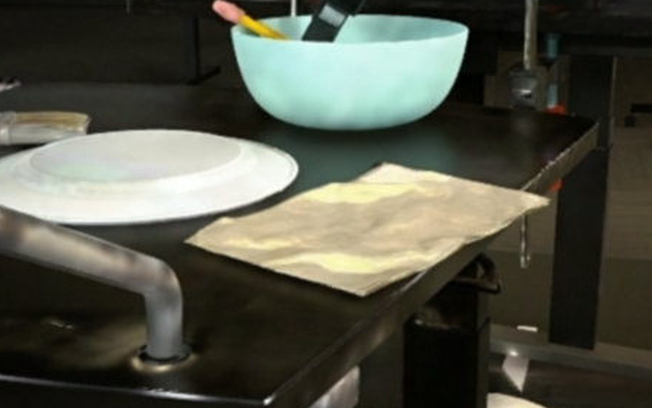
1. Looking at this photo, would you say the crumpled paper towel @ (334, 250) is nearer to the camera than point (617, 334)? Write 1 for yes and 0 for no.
1
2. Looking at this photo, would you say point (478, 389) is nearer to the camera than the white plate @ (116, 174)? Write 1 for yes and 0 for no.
0
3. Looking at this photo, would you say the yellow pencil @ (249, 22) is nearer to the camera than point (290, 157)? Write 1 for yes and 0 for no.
0
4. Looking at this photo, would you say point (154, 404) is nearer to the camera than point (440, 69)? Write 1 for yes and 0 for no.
1
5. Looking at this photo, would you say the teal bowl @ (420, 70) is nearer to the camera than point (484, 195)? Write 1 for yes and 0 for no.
0
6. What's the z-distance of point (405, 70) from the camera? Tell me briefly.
Measured from the camera, point (405, 70) is 636 millimetres away.
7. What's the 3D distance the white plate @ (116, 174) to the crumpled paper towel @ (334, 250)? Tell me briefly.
The distance separating the white plate @ (116, 174) and the crumpled paper towel @ (334, 250) is roughly 157 millimetres.
